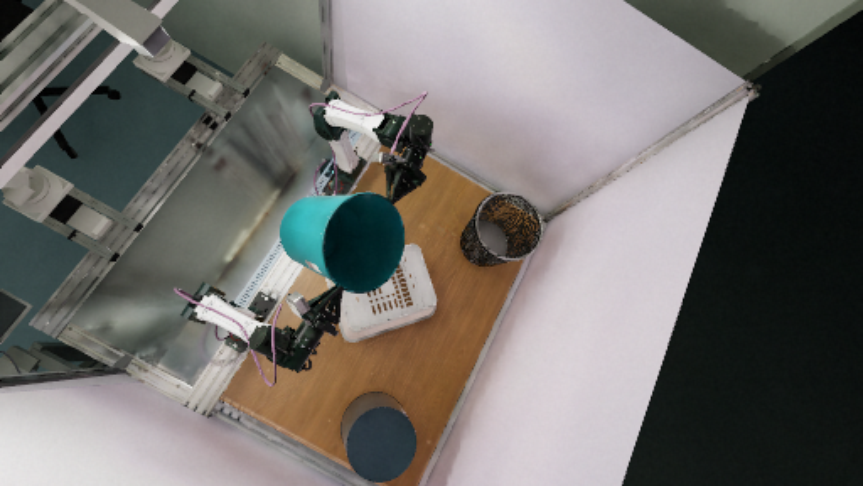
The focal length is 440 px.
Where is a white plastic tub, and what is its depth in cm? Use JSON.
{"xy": [354, 313], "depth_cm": 139.6}
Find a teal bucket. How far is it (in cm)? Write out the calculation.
Location: (348, 248)
Endpoints: (281, 243), (404, 243)
Span in the image = 404 - 281 = 123 px
Actual span ≈ 32.0 cm
Depth = focal length × actual span / span in the image = 440 × 32.0 / 123 = 114.5 cm
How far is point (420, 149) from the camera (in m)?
1.095
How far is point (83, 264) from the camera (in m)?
1.414
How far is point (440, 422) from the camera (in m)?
1.514
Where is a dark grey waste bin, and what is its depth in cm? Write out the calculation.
Location: (383, 431)
Endpoints: (345, 447), (412, 425)
Span in the image = √((412 - 345)² + (447 - 425)²) = 71 px
Actual span ≈ 18.8 cm
Depth = focal length × actual span / span in the image = 440 × 18.8 / 71 = 116.5 cm
